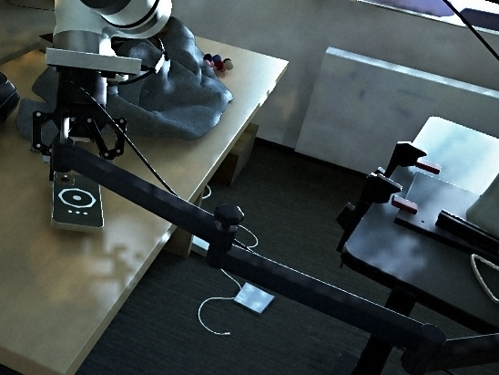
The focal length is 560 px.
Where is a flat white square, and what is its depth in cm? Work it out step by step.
Position in the image: (245, 297)
Edge pixels: (239, 291), (267, 306)
Apparent size = √((267 - 239)² + (306 - 291)²) = 32 px
Physical size ≈ 10.1 cm
Depth = focal length · physical size / apparent size = 560 · 10.1 / 32 = 176.8 cm
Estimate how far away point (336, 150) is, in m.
2.47
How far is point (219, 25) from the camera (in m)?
2.51
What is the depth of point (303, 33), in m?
2.39
